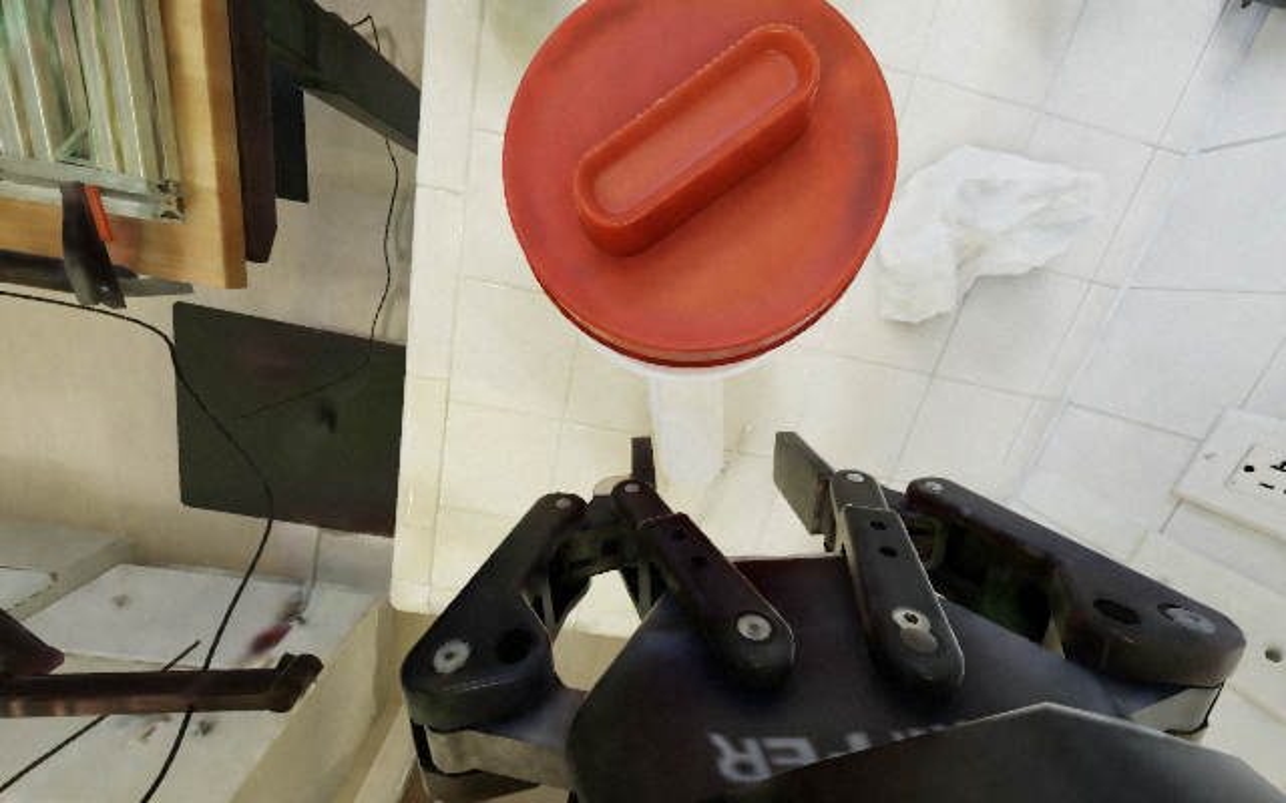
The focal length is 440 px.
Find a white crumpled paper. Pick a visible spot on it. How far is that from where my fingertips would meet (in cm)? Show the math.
Where the fingertips would meet: pixel (711, 456), depth ≈ 17.0 cm
White crumpled paper: pixel (991, 233), depth ≈ 33.5 cm
Ahead = object depth − fingertip depth = 33.5 − 17.0 = 16.5 cm
Right of the fingertips ≈ 24.2 cm
Down from the fingertips ≈ -15.0 cm
Straight-line distance = √(ahead² + right² + down²) = √(16.5² + 24.2² + (-15.0)²) = 32.9 cm
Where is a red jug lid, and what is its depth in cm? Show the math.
Pixel: (726, 193)
Edge pixels: (504, 187), (894, 187)
Size in the image = 894 − 504 = 390 px
Physical size ≈ 11.5 cm
Depth = focal length × physical size / size in the image = 440 × 11.5 / 390 = 13.0 cm
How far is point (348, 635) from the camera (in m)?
1.267
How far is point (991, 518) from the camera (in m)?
0.102
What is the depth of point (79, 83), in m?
0.405
